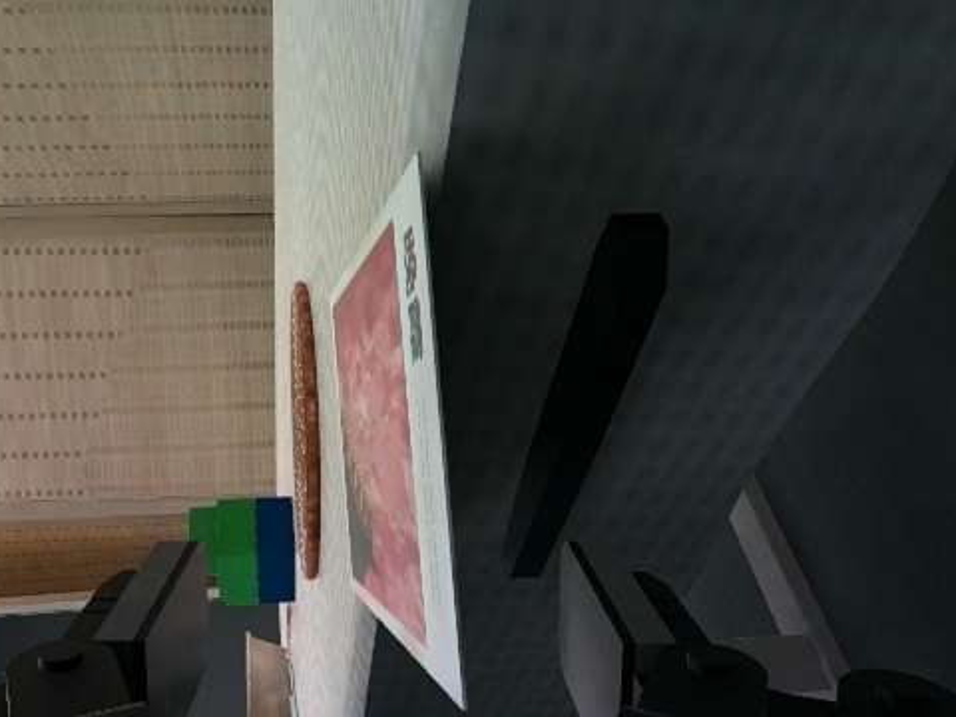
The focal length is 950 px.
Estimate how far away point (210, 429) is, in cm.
160.0
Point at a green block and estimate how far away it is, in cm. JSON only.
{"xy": [236, 552], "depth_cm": 75.3}
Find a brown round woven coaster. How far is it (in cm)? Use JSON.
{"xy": [305, 337], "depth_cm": 44.8}
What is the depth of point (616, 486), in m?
0.26
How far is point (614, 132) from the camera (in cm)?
16.8
